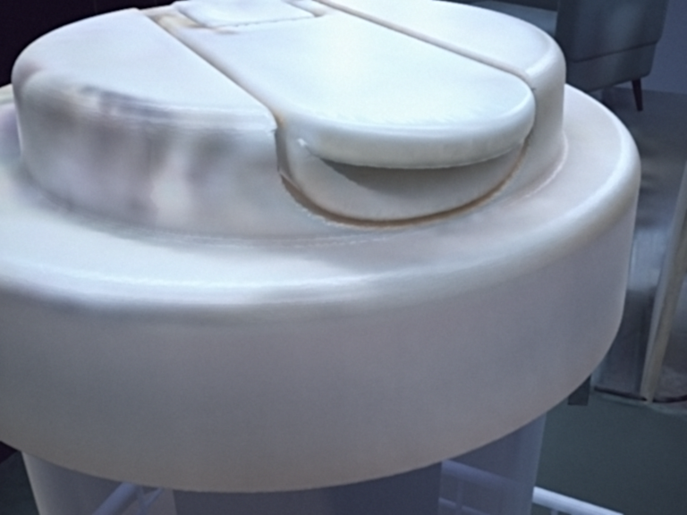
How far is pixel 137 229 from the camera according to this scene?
2.26 inches

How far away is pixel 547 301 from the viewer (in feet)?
0.194

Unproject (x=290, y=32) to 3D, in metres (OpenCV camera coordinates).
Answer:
(-0.006, -0.024, 0.076)

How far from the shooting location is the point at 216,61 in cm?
6.6

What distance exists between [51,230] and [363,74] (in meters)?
0.028

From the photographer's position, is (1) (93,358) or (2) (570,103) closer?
(1) (93,358)

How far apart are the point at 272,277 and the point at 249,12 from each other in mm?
52

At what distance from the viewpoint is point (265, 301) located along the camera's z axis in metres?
0.050

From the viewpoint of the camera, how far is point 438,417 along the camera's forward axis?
58 millimetres

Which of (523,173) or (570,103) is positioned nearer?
(523,173)

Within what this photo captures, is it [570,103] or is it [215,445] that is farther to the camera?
[570,103]

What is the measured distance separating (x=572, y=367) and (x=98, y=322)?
0.041 m

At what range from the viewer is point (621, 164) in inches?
2.77

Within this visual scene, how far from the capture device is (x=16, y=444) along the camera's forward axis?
0.061 metres

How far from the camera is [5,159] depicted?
0.236 ft

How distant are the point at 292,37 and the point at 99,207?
1.09 inches

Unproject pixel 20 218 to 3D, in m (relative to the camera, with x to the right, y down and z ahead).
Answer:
(-0.027, -0.003, 0.060)

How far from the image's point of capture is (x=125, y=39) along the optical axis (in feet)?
0.241

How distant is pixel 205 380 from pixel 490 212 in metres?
0.027

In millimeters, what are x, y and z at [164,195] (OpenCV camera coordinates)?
(-14, -5, 55)

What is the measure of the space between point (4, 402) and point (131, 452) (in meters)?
0.012
